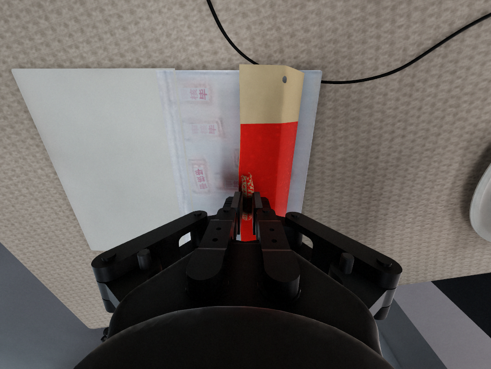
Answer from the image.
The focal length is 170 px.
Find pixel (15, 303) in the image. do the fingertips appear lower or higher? Higher.
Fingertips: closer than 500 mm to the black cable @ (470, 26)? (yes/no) Yes.
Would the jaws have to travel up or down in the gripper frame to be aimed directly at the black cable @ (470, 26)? Up.
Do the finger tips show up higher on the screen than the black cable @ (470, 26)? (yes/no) No.
